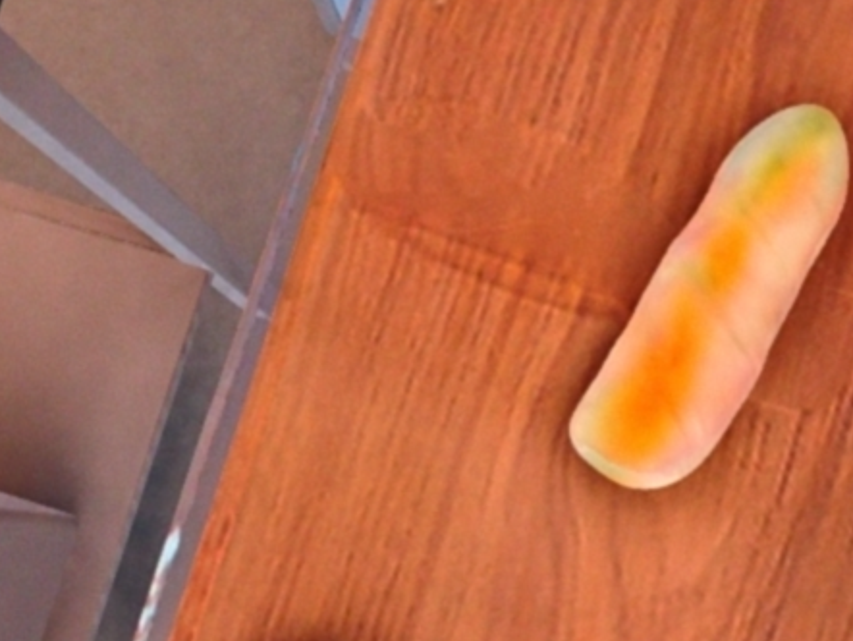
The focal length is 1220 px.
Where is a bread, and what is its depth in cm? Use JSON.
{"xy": [695, 369], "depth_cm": 27.5}
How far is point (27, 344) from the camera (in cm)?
86.7
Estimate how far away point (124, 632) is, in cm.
102.6
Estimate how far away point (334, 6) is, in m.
0.99
